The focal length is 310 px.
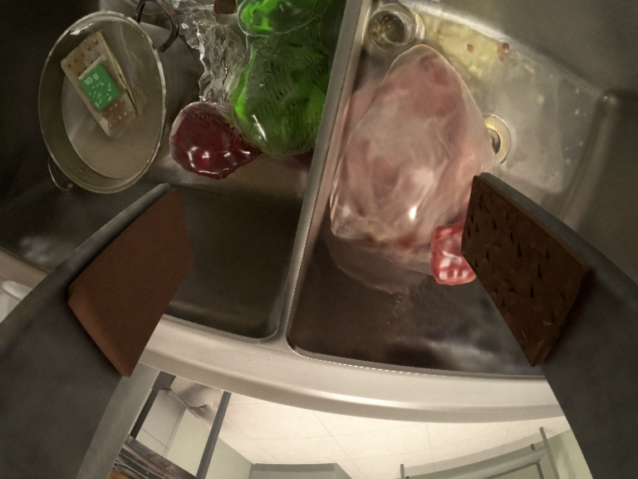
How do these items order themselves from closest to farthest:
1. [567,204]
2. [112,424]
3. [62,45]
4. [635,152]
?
[62,45]
[635,152]
[112,424]
[567,204]

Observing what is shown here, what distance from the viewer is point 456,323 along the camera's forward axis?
0.319 meters

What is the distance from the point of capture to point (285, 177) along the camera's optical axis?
470mm

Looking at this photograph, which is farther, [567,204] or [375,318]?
[567,204]

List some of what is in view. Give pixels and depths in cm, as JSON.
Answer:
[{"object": "small round container", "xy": [385, 31], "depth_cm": 34.7}, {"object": "small packet", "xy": [102, 91], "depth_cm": 30.2}, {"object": "rectangular beige box", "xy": [99, 43], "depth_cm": 26.6}]

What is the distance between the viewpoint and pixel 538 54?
32.7cm

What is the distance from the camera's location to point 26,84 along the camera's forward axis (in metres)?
0.270

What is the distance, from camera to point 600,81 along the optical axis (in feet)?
0.991

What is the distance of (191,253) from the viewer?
8.9 cm

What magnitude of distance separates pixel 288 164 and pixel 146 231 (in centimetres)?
41.1

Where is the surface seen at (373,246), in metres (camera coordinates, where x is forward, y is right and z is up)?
(0.335, 0.060, -0.008)

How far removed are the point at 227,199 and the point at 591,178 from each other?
0.630 metres

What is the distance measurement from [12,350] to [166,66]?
1.232ft

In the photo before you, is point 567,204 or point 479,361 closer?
point 479,361

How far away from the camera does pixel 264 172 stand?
1.537 feet

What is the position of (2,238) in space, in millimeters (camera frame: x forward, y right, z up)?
(254, -424, 2)

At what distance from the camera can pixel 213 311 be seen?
269 millimetres

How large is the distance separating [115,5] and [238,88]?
34.9 cm
